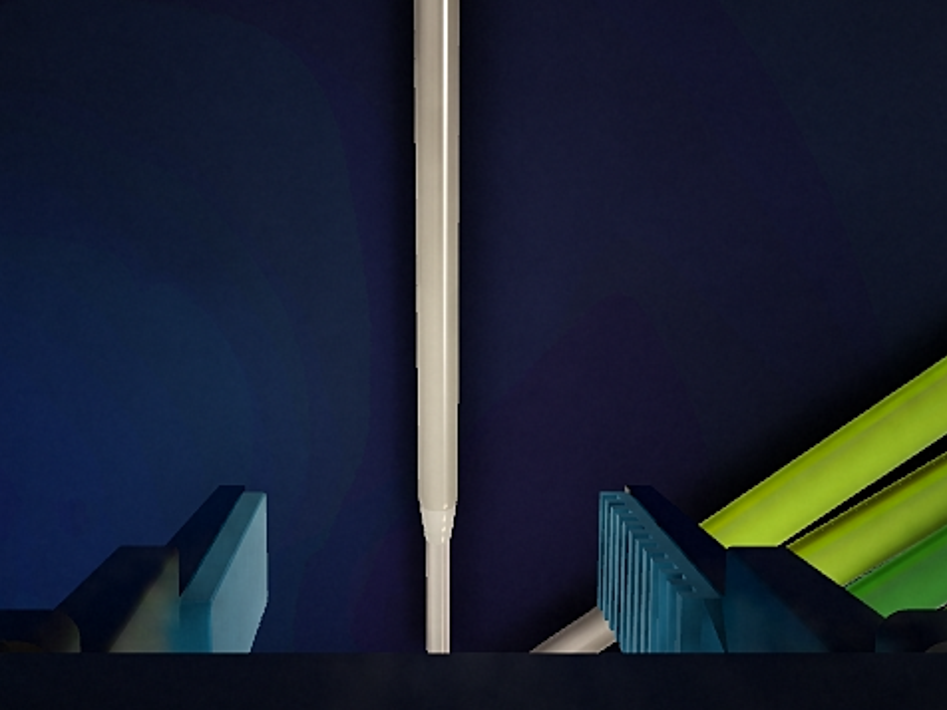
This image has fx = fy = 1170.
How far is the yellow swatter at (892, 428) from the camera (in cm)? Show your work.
Actual span: about 1.2 cm
Edges: (876, 403), (910, 455)
Apparent span = sqrt((910 - 876)^2 + (455 - 403)^2) = 62 px
Distance = focal length * actual span / apparent span = 1170 * 1.2 / 62 = 22.6 cm
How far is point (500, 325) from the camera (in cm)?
23.1
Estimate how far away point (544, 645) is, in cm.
24.7
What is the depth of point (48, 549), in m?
0.248
